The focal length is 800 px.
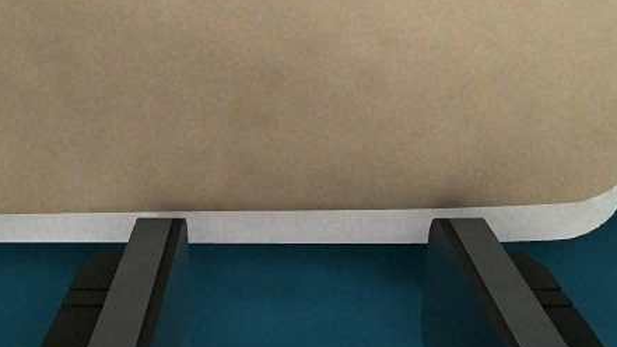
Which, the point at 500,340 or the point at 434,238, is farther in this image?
the point at 434,238

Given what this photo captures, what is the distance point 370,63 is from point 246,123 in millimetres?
19

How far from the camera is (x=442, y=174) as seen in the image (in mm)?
115

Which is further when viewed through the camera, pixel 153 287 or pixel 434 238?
pixel 434 238

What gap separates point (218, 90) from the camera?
108mm

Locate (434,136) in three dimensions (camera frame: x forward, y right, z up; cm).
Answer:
(11.3, 1.7, 0.5)

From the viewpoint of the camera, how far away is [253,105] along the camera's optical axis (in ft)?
0.358

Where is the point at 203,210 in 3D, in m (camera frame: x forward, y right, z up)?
(0.116, -0.015, -0.005)

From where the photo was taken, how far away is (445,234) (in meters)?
0.108

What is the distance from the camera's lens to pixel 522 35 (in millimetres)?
107

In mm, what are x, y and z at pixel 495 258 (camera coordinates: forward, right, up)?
(102, 24, -11)

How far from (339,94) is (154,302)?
0.039 meters

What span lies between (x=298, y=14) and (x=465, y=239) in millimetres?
37

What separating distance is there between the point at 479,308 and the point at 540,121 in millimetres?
33

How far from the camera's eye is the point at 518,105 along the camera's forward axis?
0.111 metres

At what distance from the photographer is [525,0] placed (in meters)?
0.105

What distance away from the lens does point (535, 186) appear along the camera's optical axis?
0.384 ft

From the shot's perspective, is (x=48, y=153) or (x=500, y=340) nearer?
(x=500, y=340)

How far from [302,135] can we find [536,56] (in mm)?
33

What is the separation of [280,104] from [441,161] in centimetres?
2.5

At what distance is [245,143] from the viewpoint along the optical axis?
11.1cm
